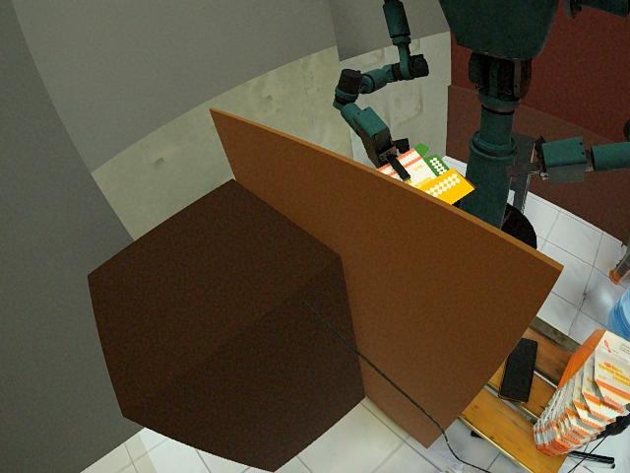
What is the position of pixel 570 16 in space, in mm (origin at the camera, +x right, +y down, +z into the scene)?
(522, -449, 391)

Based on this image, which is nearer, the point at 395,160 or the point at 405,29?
the point at 395,160

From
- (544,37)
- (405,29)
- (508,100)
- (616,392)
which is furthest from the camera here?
(405,29)

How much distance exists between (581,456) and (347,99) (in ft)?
4.46

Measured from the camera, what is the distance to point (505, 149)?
78.5 centimetres

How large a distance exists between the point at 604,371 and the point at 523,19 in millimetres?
723

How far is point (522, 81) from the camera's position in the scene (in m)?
0.62

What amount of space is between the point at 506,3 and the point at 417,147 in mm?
396

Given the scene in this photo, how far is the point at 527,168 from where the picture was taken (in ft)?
1.60

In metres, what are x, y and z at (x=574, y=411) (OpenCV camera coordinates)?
(0.480, 0.323, 0.390)

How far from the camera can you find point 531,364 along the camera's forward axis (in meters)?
0.59

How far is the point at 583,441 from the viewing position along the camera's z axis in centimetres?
35.9

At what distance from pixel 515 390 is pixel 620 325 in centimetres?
85.7

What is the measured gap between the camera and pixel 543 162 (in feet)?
1.36

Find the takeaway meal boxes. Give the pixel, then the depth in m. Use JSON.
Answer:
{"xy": [616, 381], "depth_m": 0.351}

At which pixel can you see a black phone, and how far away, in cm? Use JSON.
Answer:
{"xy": [522, 371], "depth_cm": 58.4}

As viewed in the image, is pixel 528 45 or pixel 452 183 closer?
pixel 452 183

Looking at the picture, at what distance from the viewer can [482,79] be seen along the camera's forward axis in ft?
2.31

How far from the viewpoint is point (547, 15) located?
1.411 ft
